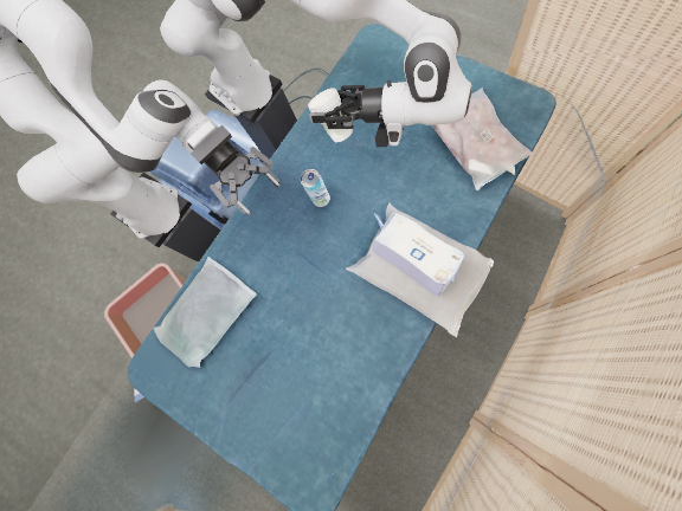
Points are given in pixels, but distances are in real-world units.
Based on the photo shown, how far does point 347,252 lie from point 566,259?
3.091ft

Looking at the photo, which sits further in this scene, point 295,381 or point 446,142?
point 446,142

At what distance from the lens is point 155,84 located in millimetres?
899

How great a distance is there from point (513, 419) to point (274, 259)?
844mm

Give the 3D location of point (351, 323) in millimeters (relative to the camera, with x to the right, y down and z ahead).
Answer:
(28, 189, 1144)

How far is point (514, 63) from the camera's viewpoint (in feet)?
4.180

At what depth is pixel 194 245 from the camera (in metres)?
1.443

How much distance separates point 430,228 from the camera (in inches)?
44.99

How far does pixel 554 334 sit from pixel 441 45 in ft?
3.047

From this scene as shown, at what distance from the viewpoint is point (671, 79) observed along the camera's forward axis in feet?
3.338

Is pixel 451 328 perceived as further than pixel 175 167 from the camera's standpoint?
No

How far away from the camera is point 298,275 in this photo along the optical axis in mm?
1208

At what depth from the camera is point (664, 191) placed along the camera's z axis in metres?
0.966

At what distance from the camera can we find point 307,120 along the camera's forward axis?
134.4cm

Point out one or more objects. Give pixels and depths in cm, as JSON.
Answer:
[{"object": "light blue drink can", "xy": [321, 193], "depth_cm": 116.9}, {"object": "frosted bag", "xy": [484, 150], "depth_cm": 115.2}]

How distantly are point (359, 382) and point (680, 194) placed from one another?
0.870 m

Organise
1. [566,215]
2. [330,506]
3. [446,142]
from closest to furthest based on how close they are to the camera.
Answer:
[330,506]
[446,142]
[566,215]

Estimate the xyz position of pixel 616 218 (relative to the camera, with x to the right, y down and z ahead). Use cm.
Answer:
(83.3, -11.3, 121.5)
